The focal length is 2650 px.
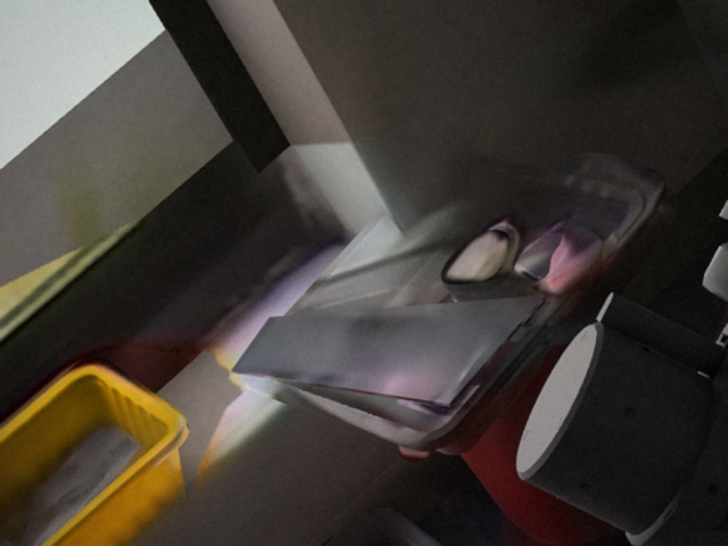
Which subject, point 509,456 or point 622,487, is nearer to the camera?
point 622,487

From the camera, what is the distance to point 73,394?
162.8cm

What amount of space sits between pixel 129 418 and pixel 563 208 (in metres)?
0.292

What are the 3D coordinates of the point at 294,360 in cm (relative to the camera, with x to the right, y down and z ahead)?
(-4.1, 5.1, 156.5)

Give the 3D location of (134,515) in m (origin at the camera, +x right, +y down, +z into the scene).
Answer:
(-0.135, 0.143, 1.559)

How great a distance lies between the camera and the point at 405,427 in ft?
4.847

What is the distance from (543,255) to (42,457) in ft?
1.103

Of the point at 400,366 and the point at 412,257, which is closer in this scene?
the point at 400,366

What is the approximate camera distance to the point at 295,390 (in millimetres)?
1552

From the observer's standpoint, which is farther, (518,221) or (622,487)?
(518,221)

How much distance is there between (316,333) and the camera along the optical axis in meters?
1.575

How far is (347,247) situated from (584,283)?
19.8 centimetres

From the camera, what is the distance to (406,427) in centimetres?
147.9

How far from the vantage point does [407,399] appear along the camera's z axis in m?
1.484

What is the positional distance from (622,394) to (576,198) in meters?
0.612

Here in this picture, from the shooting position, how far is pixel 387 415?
155.4 cm

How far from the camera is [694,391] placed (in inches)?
38.42
